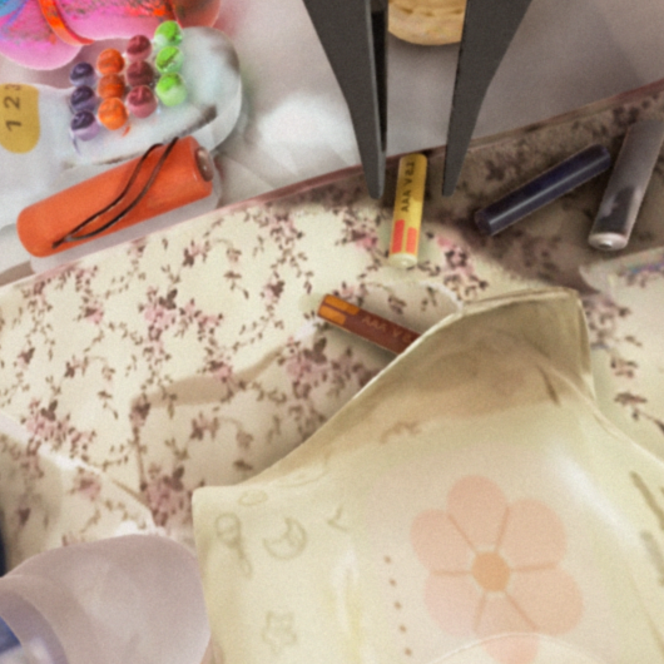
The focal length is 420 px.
The span of the gray battery @ (633, 173) along its longest direction is 46 millimeters.
To grasp the orange cylinder, the gripper must open about 28 millimeters.
The gray battery @ (633, 173) sits 135 millimeters from the camera.
Of the yellow battery @ (409, 208) and the orange cylinder, the more distant from the viewpoint is the orange cylinder.
